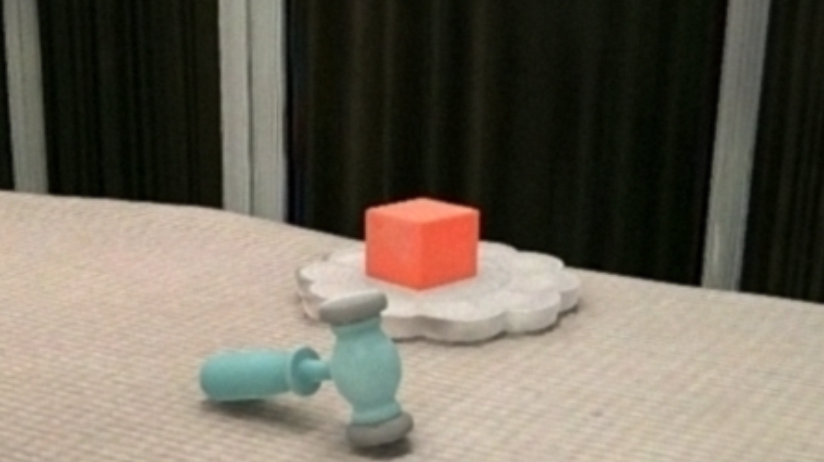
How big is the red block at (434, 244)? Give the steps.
Real span ~ 7.2 cm
Edge pixels: (366, 244), (478, 244)
Span in the image = 478 - 366 = 112 px
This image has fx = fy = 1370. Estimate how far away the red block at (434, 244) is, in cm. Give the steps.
Distance from the camera = focal length * real span / span in the image = 1370 * 7.2 / 112 = 88.1 cm
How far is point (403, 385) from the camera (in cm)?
74.8
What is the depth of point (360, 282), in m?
0.876
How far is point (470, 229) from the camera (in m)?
0.875
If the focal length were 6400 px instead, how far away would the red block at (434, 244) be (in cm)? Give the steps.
Distance from the camera = focal length * real span / span in the image = 6400 * 7.2 / 112 = 411.4 cm
